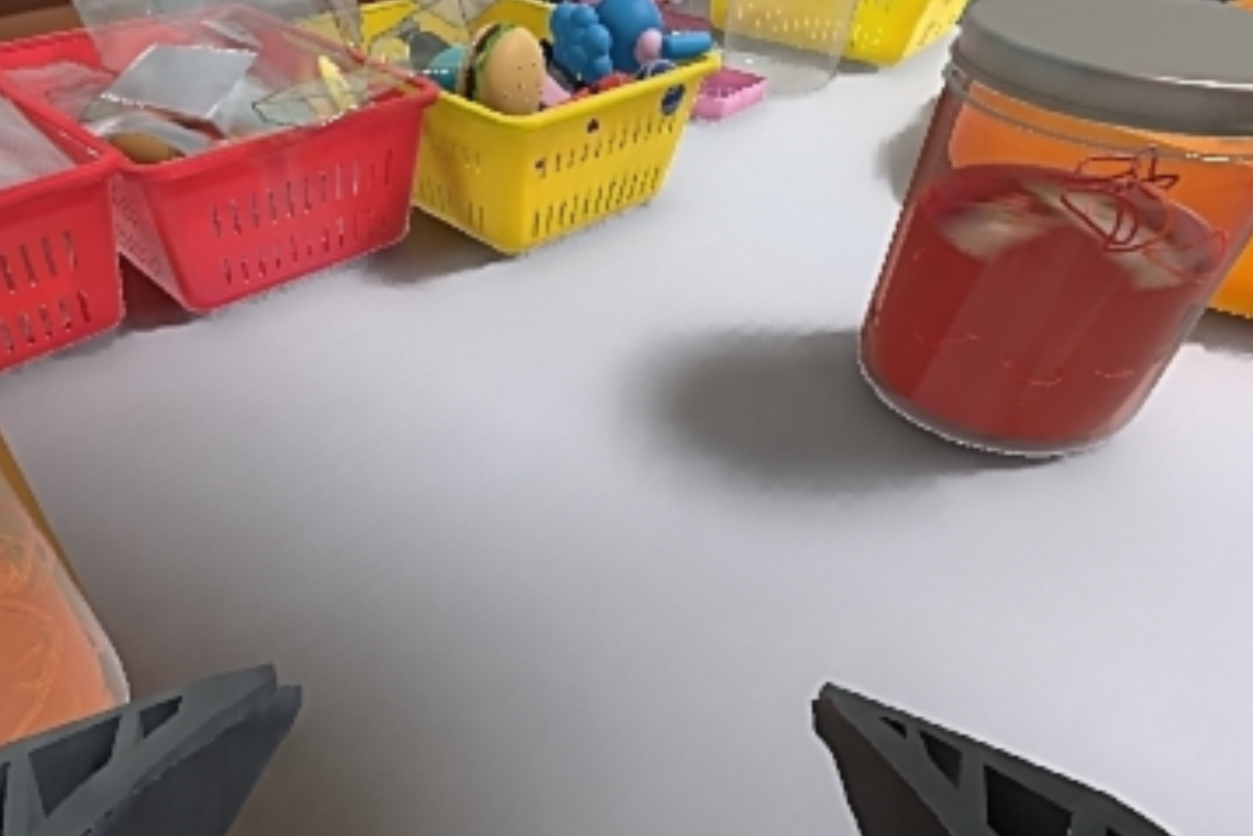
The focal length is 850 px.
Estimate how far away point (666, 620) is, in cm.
20.5
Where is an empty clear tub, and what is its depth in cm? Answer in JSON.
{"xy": [792, 29], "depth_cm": 44.2}
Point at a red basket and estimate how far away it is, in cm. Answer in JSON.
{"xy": [386, 141], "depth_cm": 30.0}
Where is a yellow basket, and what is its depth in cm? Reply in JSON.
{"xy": [467, 187], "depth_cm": 32.4}
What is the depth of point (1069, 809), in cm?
8.7
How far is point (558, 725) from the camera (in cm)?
18.4
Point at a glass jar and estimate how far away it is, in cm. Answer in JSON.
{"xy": [1027, 344], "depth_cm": 22.3}
